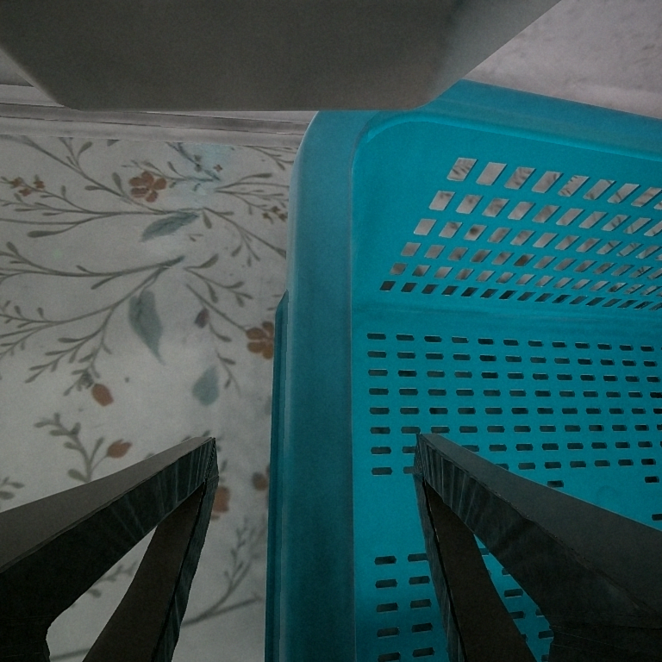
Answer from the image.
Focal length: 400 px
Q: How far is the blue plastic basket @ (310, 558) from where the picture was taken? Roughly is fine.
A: Roughly 3 in.
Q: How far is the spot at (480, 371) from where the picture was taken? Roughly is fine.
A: Roughly 8 in.
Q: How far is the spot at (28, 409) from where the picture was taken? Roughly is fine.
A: Roughly 6 in.
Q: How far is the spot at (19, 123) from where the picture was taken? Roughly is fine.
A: Roughly 8 in.
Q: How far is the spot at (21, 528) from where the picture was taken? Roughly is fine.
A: Roughly 2 in.
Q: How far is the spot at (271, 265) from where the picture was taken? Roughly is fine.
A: Roughly 8 in.
